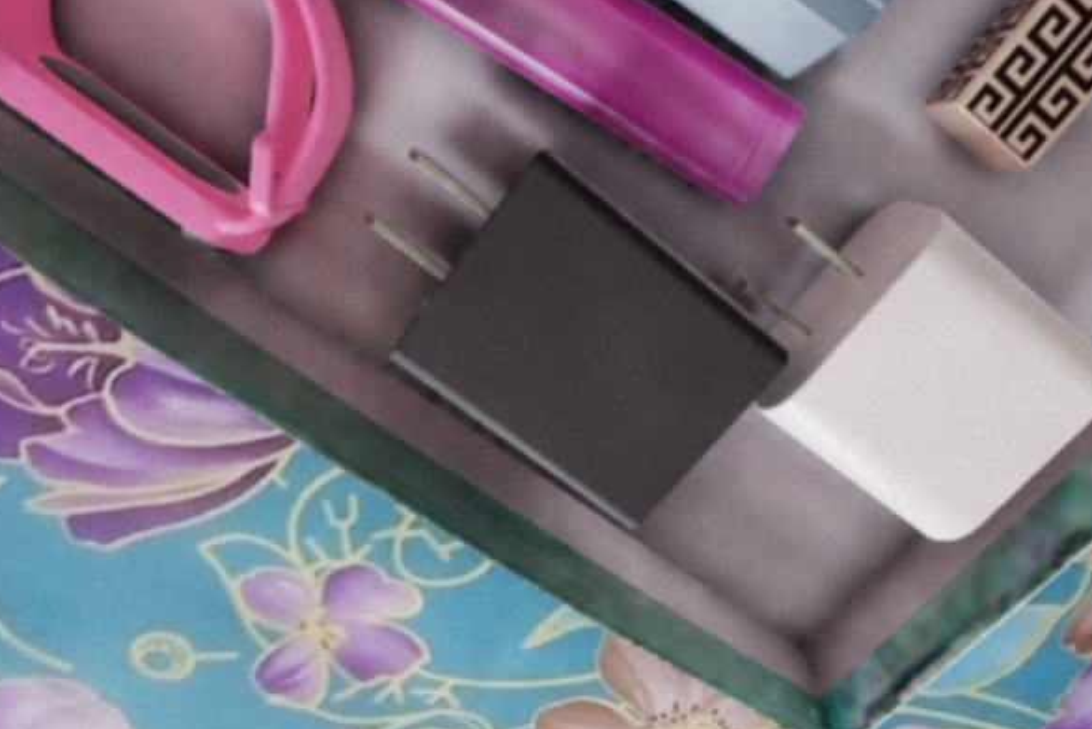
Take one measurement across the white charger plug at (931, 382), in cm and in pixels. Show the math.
Physical span ≈ 4.9 cm
Edge pixels: (814, 279), (1035, 473)
Span in pixels = √((1035 - 814)² + (473 - 279)²) = 294 px
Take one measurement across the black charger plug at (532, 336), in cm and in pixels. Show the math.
Physical span ≈ 4.0 cm
Edge pixels: (469, 413), (632, 216)
Span in pixels = √((632 - 469)² + (413 - 216)²) = 256 px
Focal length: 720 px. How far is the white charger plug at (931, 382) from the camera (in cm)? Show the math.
Distance = focal length · physical span / span in pixels = 720 · 4.9 / 294 = 12.0 cm
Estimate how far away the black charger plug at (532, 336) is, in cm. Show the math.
Distance = focal length · physical span / span in pixels = 720 · 4.0 / 256 = 11.2 cm
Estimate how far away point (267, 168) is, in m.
0.113
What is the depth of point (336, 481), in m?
0.157
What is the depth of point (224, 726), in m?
0.178
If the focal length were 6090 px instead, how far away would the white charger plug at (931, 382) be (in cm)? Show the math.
Distance = focal length · physical span / span in pixels = 6090 · 4.9 / 294 = 101.5 cm
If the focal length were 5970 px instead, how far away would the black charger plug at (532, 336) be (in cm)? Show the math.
Distance = focal length · physical span / span in pixels = 5970 · 4.0 / 256 = 93.3 cm
